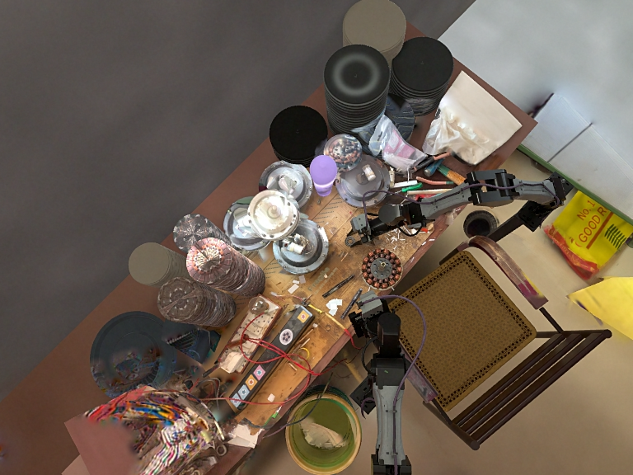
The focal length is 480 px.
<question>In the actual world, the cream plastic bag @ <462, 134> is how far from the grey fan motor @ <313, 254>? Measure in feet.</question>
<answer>2.1 ft</answer>
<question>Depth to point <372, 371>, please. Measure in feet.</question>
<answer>3.9 ft</answer>
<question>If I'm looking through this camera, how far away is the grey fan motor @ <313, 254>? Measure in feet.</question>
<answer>5.1 ft</answer>
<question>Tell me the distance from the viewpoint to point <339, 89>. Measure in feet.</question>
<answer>4.7 ft</answer>
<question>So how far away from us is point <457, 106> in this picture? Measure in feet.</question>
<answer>5.3 ft</answer>
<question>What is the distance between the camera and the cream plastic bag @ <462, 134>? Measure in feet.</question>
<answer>5.3 ft</answer>
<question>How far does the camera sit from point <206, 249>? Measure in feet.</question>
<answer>3.9 ft</answer>
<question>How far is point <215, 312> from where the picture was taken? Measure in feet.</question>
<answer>4.5 ft</answer>
